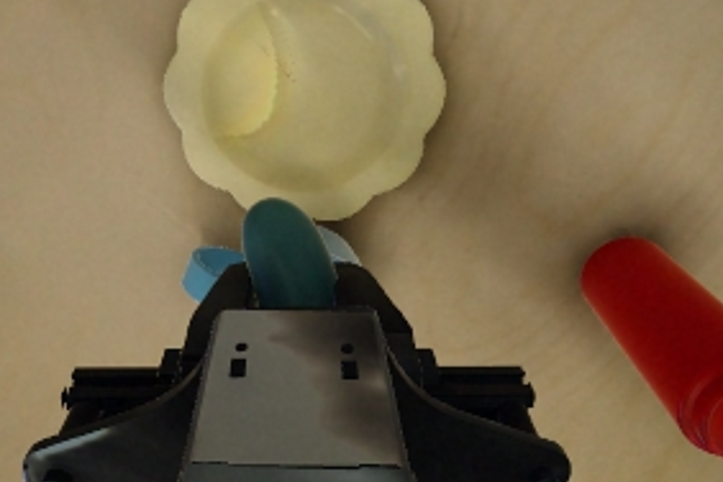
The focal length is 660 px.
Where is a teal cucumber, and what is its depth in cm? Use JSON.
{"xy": [288, 265], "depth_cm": 15.6}
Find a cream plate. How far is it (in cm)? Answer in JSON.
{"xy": [311, 70], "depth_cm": 23.3}
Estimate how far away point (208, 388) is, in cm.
9.2
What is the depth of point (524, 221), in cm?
25.6
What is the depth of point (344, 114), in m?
0.24
